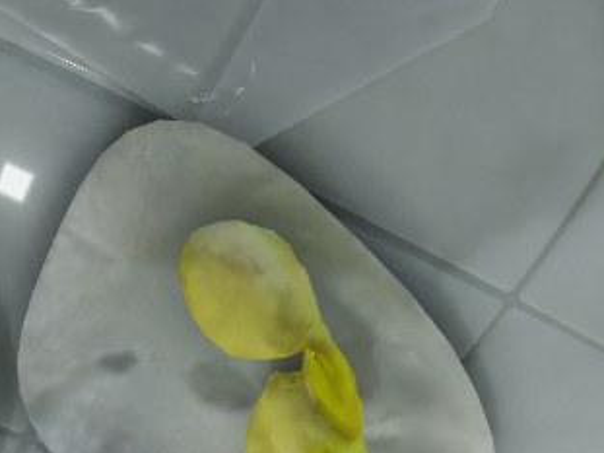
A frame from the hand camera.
From where the camera sits, does the clear plastic wrap at (201, 16) lie nearer than point (546, 35)? True or false? Answer: true
From where the camera sits, does point (476, 82) lie nearer than point (232, 393)? True or false? Answer: true
From where the camera sits, does point (521, 380) lie nearer than point (550, 158)? True or false? Answer: false
How much distance separates the camera from point (55, 306)? [m] Leave out the unit. Answer: 0.15
Depth to point (303, 247), please. [m] Leave out the unit. Answer: 0.16
